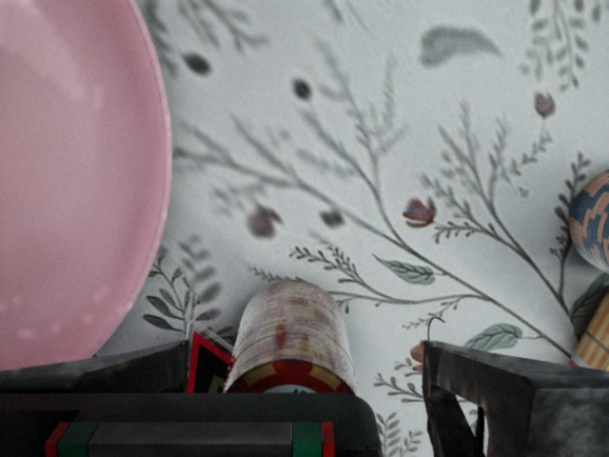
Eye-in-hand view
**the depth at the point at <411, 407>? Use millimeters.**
That's 228 millimeters.

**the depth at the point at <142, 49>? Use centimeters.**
I'd estimate 17.4 centimeters.

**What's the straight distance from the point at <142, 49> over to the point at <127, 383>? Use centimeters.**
Roughly 10.3 centimeters.

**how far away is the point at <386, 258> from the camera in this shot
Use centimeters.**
Estimated at 21.5 centimeters.

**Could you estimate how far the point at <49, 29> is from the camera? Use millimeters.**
192 millimeters.

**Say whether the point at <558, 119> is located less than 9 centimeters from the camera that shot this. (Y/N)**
N.

